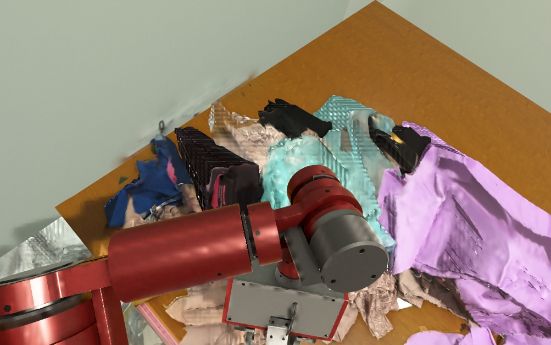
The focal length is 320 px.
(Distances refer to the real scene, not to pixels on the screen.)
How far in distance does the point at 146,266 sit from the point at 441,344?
0.582m

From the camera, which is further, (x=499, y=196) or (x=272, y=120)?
(x=272, y=120)

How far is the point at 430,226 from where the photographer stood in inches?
21.92

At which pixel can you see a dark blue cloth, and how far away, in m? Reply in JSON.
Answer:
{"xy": [148, 187], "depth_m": 0.652}

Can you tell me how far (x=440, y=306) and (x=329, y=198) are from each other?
49.8 cm

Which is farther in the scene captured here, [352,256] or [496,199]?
[496,199]

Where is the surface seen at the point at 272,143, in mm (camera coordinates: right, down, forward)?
(-7, -60, 660)

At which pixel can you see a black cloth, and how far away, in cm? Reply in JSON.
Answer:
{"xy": [291, 122], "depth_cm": 68.1}

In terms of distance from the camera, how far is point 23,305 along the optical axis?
241 mm

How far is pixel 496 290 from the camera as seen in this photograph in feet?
1.640

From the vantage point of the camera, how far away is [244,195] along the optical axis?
532 mm

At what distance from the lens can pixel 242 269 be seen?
0.898 ft

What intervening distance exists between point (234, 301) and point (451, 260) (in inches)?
14.26

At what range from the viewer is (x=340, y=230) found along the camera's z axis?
0.822 ft

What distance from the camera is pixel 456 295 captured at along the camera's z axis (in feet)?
1.823

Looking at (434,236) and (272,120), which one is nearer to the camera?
(434,236)

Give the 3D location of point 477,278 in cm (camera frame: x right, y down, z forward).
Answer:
(30.6, 16.1, 48.6)

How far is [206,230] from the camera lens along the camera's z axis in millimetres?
267

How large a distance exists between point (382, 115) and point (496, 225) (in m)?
0.344
